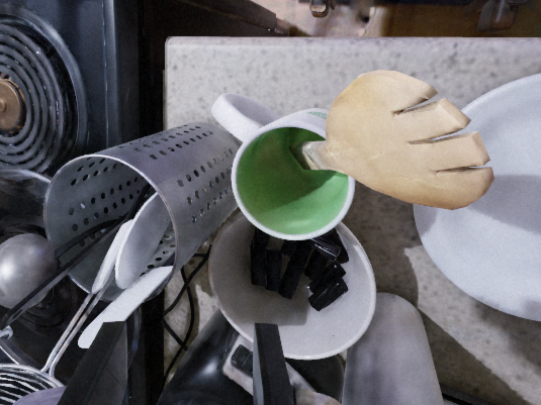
<question>Does the robot need to move its hand up or down, as its camera sees things, to point at the wooden spatula at [390, 166]?</question>
<answer>Go up to aim at the wooden spatula at [390, 166].</answer>
<question>sideways and vertical correction to aim the gripper at the white mug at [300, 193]?</question>
<answer>That's 7.9 centimetres right and 0.3 centimetres up.</answer>
<question>The wooden spatula at [390, 166], left or right of the fingertips, and how much?</question>
<answer>My estimate is 8.2 centimetres right.</answer>
<question>What distance along the pointing axis separates the jaws from the white mug?</question>
<answer>22.6 centimetres in the pointing direction.</answer>
<question>The ladle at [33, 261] right of the gripper? Answer yes or no.</question>
<answer>no</answer>
<question>Align with the black handled utensil at [114, 226]: left or right?</question>
<answer>It's left for the black handled utensil at [114, 226].</answer>
<question>Does the white bowl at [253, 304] appear on the right-hand side relative to the gripper? Answer yes or no.</question>
<answer>yes</answer>
<question>How far is pixel [335, 300] from the end of the gripper fingers?</question>
<answer>I'd put it at 31.4 centimetres.</answer>
